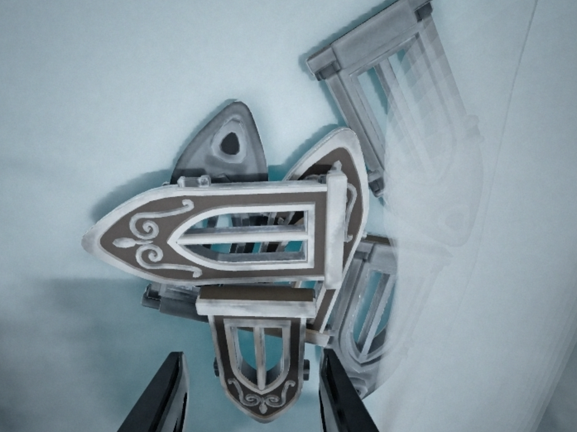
(1) From the wrist camera view, how far is the point at column 375, row 140 from the fingertips? Reply in plain English.
Solution: The point at column 375, row 140 sits 8.2 centimetres from the gripper's fingertips.
(2) Is the point at column 397, row 13 located on the left relative to the gripper in this image? True or false?
Solution: False
(3) What's the distance from the claw tips to the point at column 362, row 228? Reply in plain English.
Solution: The distance separating the point at column 362, row 228 from the fingertips is 5.8 centimetres.
(4) How far must you still advance to be level with the point at column 397, row 13? Reply in plain English.
Solution: The gripper's remaining advance to be level with the point at column 397, row 13 is 3.8 centimetres.
